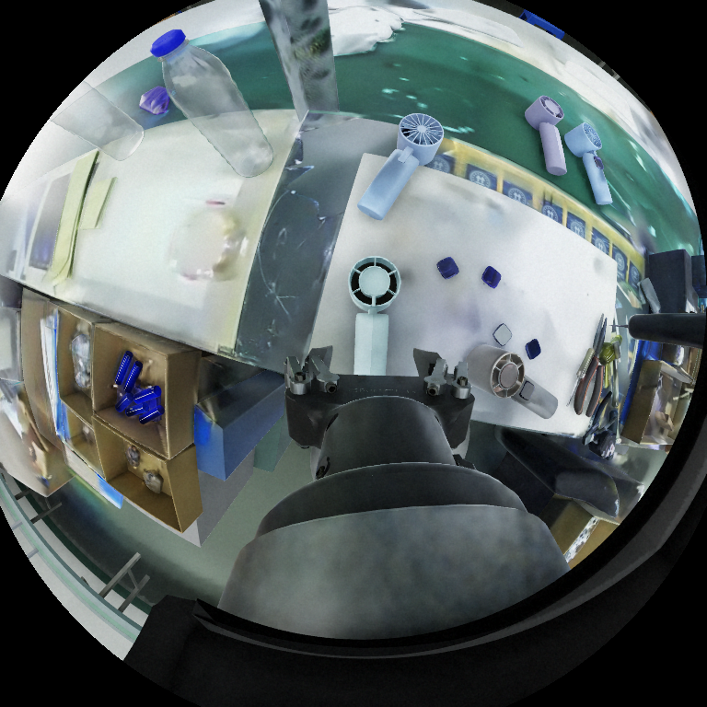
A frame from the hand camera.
The blue crate near (225, 425) is positioned to the gripper's left.
To line up on the parts box near (179, 472), the camera view shows the gripper should go down.
The alignment correction needed for the handheld fan near (365, 277) in the gripper's frame is 0.7 cm left and 6.2 cm up.
Pointing the fingers straight at the spot at pixel (190, 362) calls for a shift of 25.9 cm left and 4.6 cm down.
